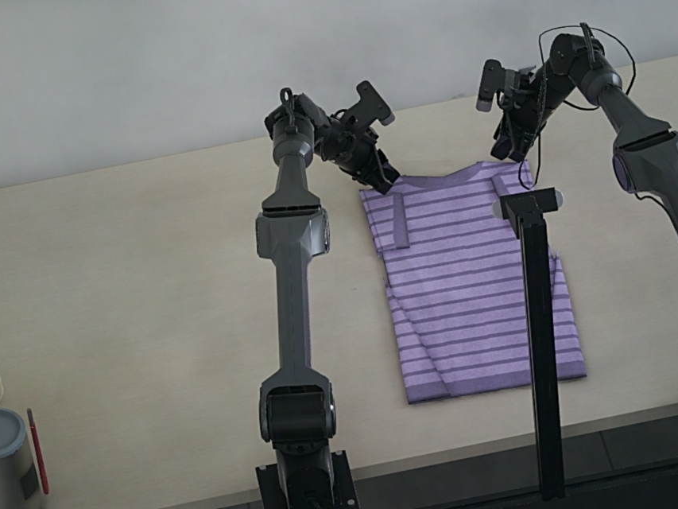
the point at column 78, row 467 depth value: 4.33 m
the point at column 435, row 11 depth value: 4.67 m
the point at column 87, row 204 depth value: 4.70 m
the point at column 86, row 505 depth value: 4.28 m
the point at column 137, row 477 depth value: 4.30 m
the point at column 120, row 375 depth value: 4.44 m
